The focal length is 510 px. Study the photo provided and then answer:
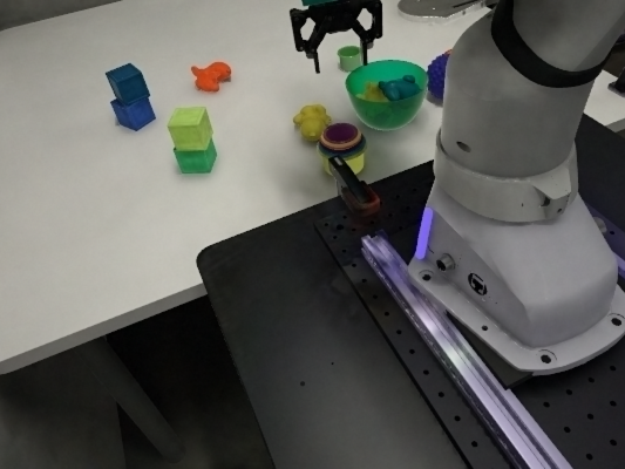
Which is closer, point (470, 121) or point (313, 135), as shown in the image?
point (470, 121)

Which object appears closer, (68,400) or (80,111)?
(68,400)

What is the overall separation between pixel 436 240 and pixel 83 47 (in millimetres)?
1244

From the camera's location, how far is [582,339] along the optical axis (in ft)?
1.452

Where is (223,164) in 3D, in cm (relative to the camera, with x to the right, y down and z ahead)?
(-16.2, -12.7, 94.5)

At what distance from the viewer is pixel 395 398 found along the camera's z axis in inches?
18.94

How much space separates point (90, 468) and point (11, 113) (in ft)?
2.544

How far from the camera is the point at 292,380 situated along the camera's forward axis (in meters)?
0.507

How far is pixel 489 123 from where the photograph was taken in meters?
0.379

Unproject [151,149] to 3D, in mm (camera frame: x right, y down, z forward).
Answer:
(-310, -164, 1006)

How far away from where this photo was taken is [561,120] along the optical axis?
1.216 ft

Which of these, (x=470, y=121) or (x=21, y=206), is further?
(x=21, y=206)

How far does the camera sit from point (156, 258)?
0.798 meters

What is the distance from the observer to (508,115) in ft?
1.206

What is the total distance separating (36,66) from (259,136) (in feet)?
2.354

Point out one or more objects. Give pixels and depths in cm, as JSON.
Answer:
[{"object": "light green block", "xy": [188, 136], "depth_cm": 87.0}, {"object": "dark blue block", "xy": [124, 82], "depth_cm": 99.5}, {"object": "small bowl", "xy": [340, 131], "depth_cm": 88.1}, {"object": "dark green block", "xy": [204, 163], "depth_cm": 91.5}, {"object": "red orange toy", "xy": [205, 81], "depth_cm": 112.1}]

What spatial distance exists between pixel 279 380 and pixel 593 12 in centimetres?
40.3

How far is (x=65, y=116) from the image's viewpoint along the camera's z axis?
1.132m
